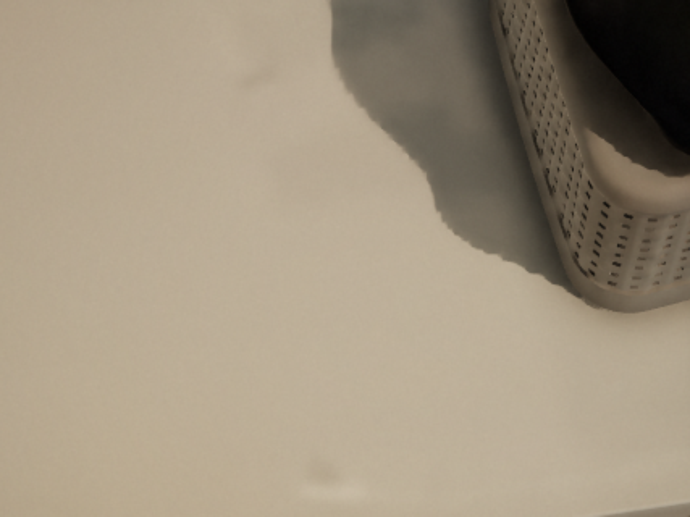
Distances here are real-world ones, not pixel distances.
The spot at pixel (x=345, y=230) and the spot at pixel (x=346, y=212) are 0.2 in apart.
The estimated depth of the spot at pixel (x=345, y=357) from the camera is 29.6 in.
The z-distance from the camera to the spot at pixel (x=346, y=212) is 30.0 in.
